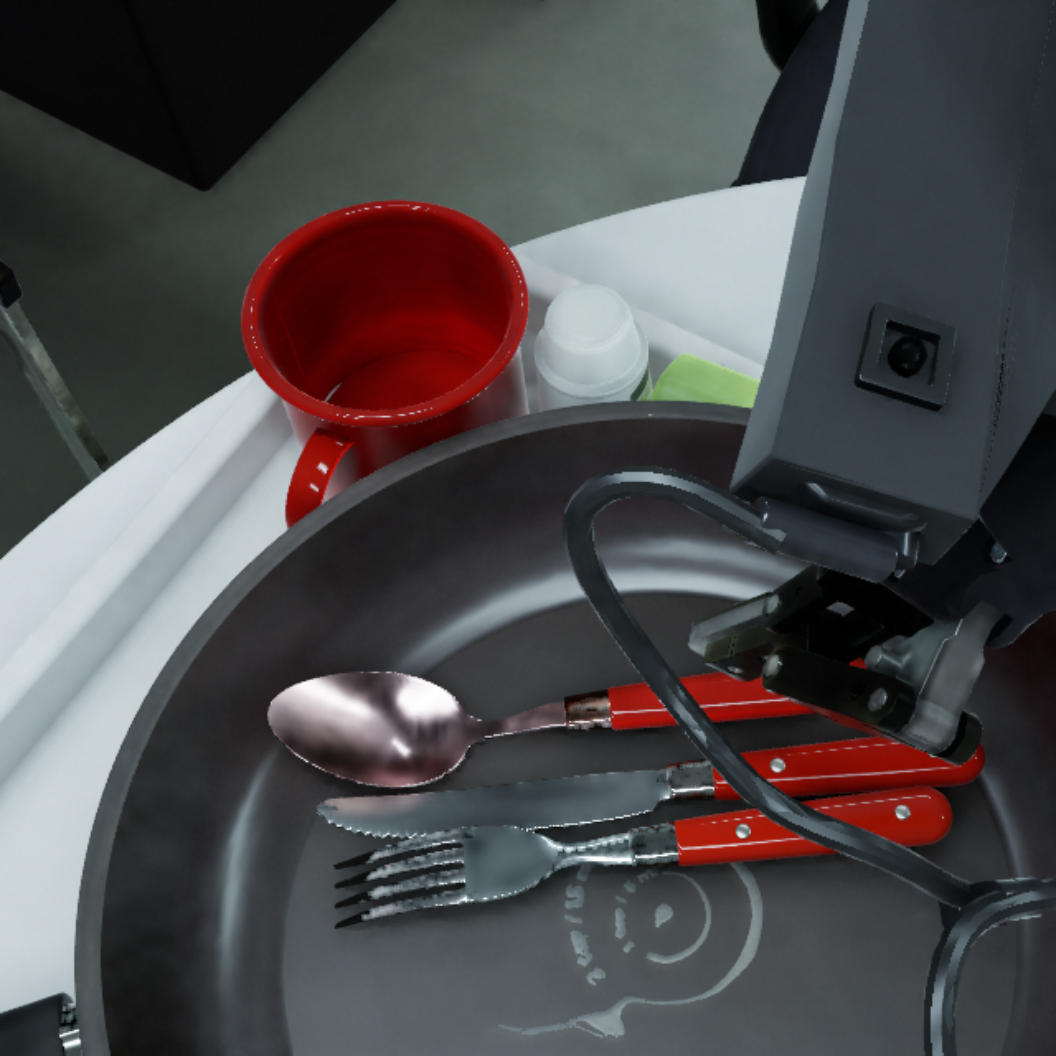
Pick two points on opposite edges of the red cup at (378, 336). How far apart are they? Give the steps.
Actual size ≈ 8.9 cm
Opposite edges: (270, 388), (521, 268)
Apparent size = √((521 − 270)² + (388 − 268)²) = 278 px
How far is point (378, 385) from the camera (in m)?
0.612
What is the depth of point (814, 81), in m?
1.066
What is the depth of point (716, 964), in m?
0.503
